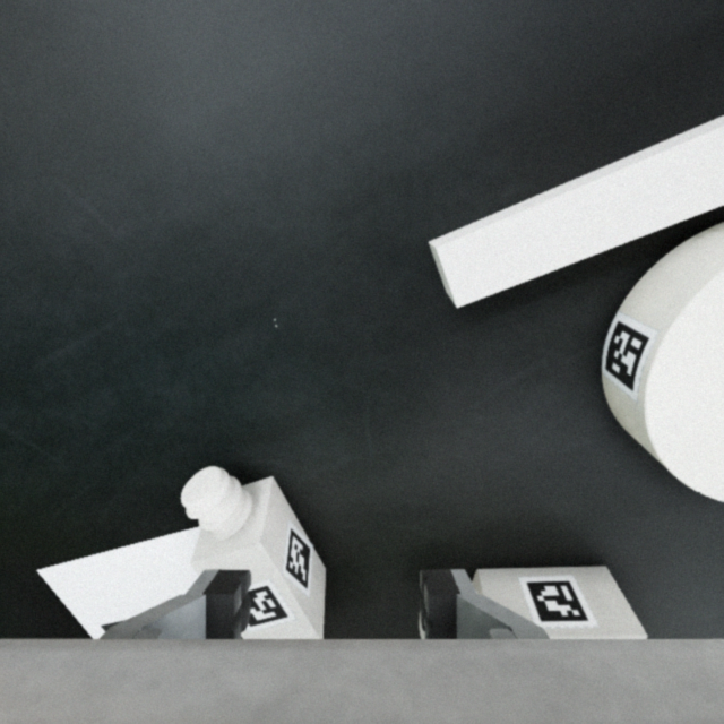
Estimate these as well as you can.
Q: Which sits in front relative to the camera, the spot at pixel (117,367) or the spot at pixel (364,258)?
A: spot at pixel (364,258)
Q: I need the actual distance from the spot at pixel (111,77) to the spot at pixel (364,258), not the on-screen one. (Unit: m) A rough figure will do. Number only.
A: 0.11
Q: Depth check: is the spot at pixel (532,234) in front of the spot at pixel (111,77) from the camera's point of view?
A: Yep.
Q: Any idea how far the spot at pixel (505,302) is from the spot at pixel (117,367), in m? A rough figure will do. Number only.
A: 0.17
Q: the depth at the spot at pixel (505,302), in m? A rough figure will do. Number only.
A: 0.15
Q: Checking: how far is the spot at pixel (91,52) from my camera right now, in m? A rough figure will do. Number only.
A: 0.13
